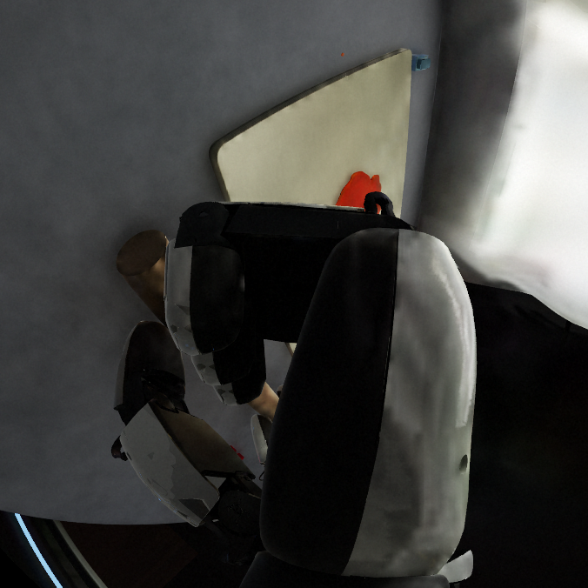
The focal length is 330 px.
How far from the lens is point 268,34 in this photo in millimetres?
132

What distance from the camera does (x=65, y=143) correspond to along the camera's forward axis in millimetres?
98

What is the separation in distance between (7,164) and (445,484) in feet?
0.51

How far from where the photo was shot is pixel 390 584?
4.3 cm

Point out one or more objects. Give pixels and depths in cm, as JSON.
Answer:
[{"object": "cream board", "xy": [317, 153], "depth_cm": 20.9}]

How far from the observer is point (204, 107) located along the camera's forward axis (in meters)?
0.14

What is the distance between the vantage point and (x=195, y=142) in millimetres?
144

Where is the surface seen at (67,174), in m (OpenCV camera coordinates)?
(-0.095, -0.042, 0.105)

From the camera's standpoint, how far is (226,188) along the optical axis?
166mm

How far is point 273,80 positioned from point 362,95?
0.292ft

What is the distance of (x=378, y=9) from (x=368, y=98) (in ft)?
0.25

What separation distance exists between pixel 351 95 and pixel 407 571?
252mm

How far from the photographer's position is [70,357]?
0.478ft

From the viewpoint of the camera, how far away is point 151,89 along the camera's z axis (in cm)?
11.1

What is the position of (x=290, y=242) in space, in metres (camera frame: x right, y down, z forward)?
(-0.001, -0.014, 0.089)

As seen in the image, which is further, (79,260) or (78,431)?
(78,431)

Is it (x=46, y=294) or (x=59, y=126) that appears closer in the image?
(x=59, y=126)

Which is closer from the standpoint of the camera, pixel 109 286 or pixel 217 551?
pixel 217 551
